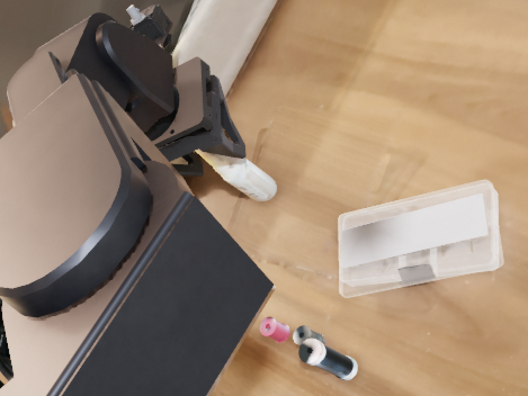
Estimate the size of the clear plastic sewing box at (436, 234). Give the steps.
Actual size ≈ 13.0 cm
Opposite edges: (339, 253), (498, 223)
Size in pixels = sqrt((498 - 339)^2 + (253 - 223)^2) = 162 px
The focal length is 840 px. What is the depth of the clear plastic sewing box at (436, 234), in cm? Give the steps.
Depth = focal length * actual size / size in pixels = 840 * 13.0 / 162 = 67.4 cm
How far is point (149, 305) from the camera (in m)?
0.34
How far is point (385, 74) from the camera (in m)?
0.77
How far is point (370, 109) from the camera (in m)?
0.77
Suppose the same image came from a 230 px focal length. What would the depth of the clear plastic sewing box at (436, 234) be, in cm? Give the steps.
Depth = focal length * actual size / size in pixels = 230 * 13.0 / 162 = 18.5 cm
